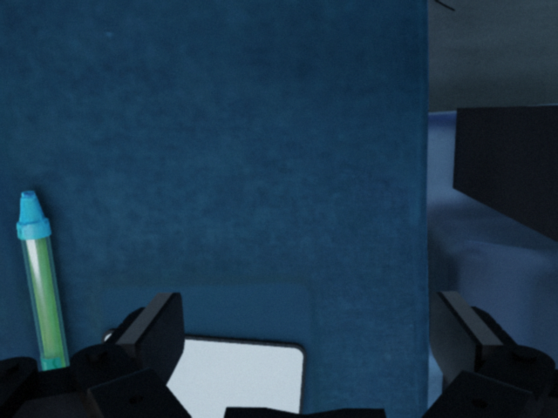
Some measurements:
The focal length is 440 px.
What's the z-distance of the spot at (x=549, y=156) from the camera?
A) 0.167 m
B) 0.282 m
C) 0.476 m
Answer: C
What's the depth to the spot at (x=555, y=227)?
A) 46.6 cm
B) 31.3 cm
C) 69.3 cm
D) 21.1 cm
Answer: A
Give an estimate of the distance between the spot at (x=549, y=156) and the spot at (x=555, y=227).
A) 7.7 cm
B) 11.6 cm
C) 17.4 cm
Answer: A
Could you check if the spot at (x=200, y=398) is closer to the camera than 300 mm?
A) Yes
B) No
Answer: B
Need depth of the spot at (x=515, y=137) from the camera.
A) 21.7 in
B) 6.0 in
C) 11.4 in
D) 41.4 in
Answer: A
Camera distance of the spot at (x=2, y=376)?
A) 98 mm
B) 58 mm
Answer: A
